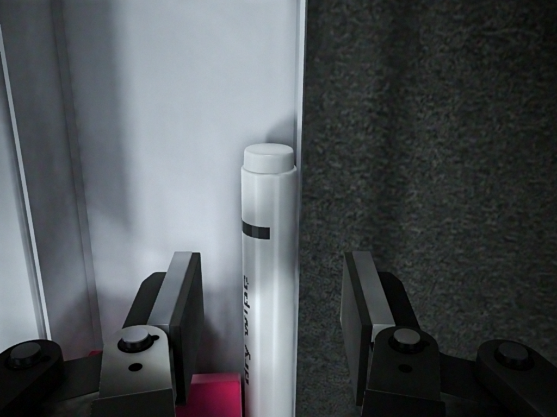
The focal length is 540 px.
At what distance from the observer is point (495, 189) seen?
0.801 m

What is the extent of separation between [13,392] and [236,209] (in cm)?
8.3

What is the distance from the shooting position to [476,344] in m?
0.895

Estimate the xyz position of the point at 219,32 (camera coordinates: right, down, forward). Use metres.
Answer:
(-0.016, -0.047, 0.145)

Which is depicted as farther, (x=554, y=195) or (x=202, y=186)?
(x=554, y=195)

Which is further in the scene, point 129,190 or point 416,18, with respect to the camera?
point 416,18

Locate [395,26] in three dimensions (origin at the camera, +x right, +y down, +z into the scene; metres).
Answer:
(0.162, -0.251, 0.751)

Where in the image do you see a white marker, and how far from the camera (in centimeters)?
(261, 262), 14.9 centimeters

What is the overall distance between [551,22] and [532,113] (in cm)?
11.9

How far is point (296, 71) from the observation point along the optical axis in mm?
144

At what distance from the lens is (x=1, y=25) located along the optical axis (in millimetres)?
130

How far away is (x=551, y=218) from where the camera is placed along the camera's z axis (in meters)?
0.799

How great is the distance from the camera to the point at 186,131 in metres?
0.156

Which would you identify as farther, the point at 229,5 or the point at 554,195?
the point at 554,195

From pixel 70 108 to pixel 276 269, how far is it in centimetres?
7.7

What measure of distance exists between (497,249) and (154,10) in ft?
2.582

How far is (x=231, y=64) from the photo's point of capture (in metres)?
0.147

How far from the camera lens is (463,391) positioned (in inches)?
4.02
